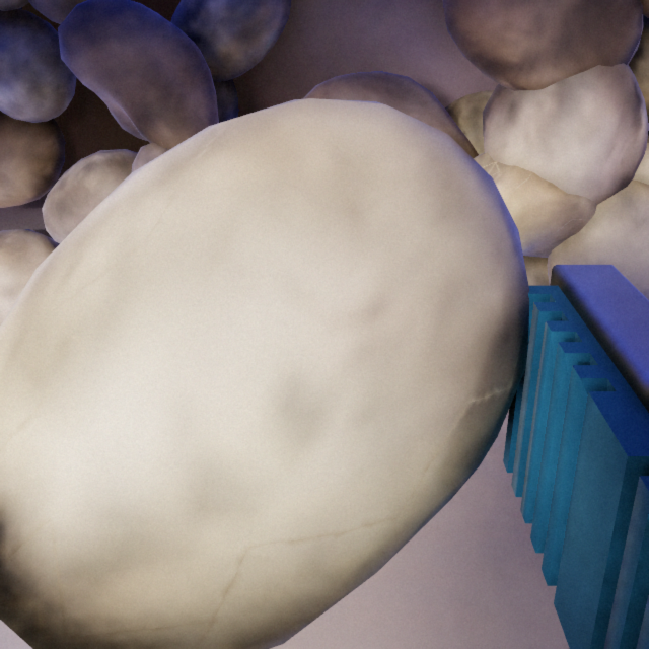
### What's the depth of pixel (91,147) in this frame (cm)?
It's 33.4 cm away.

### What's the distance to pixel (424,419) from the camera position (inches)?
Depth: 2.5 in.

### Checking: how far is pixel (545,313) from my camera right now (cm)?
The camera is 6.9 cm from pixel (545,313).

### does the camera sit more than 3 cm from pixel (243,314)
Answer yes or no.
yes

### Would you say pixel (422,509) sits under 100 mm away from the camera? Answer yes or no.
yes

